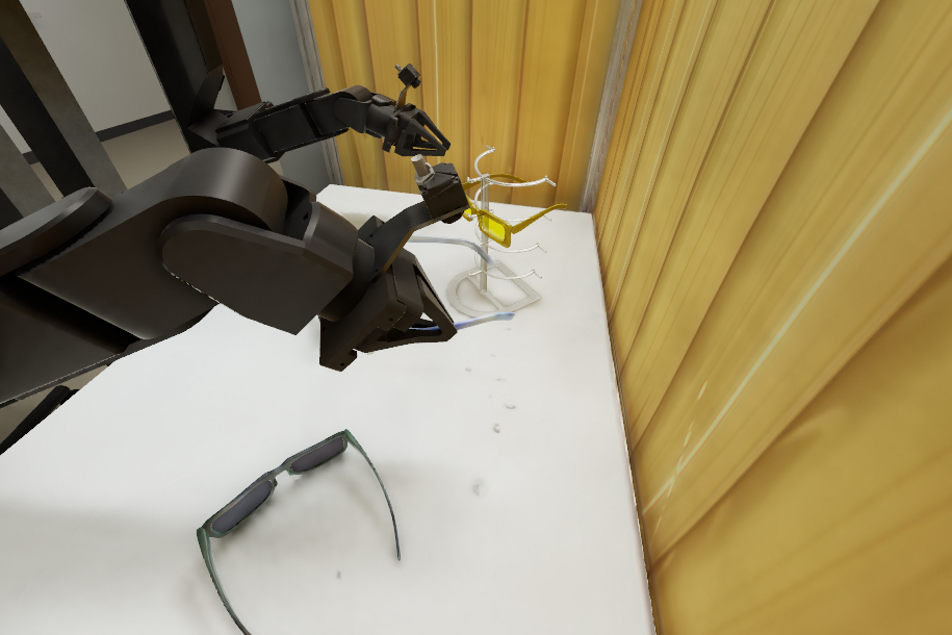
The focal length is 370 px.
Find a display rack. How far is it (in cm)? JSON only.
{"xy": [483, 271], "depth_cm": 64.5}
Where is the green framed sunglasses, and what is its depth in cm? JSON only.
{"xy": [213, 524], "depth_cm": 34.8}
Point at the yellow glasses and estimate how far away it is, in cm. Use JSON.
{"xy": [496, 230], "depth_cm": 54.0}
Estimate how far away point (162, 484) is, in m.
0.403
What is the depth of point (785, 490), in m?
0.212
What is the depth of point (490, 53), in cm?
83.2
